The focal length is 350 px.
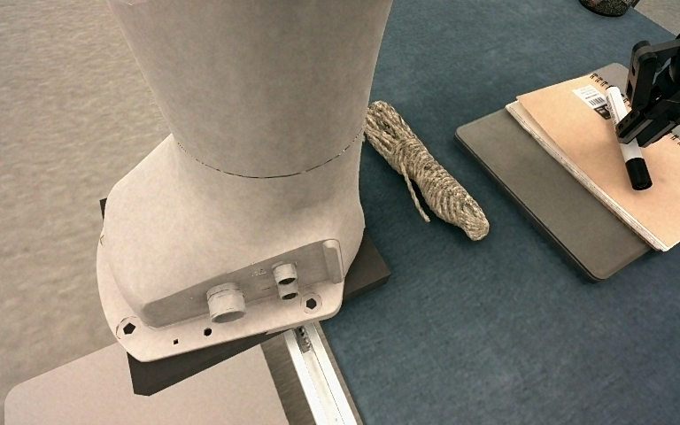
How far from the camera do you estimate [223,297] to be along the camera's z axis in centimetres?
21.7

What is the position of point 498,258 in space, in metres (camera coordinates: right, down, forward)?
(0.152, 0.044, 0.333)

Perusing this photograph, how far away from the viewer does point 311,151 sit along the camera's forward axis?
16.0cm

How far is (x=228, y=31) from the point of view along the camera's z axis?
0.10 meters

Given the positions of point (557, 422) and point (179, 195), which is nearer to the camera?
point (179, 195)

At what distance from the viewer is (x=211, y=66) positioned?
11.5cm

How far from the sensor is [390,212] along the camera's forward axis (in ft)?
1.16

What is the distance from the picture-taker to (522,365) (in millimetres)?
284

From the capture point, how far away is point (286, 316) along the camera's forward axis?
26.2cm

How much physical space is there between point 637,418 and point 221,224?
34.3 centimetres

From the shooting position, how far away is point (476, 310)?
305 millimetres

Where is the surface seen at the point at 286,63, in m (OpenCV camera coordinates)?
(-0.018, -0.050, 0.116)

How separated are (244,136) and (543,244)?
0.32 metres

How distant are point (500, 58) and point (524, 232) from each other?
11.36 inches

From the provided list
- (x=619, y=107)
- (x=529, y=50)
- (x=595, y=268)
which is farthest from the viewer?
(x=529, y=50)

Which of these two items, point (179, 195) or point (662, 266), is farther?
point (662, 266)

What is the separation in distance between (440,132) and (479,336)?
0.23m

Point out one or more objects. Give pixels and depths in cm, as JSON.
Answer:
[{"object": "grey laptop", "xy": [519, 154], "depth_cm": 38.4}, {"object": "white marker", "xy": [615, 106], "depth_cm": 39.7}]
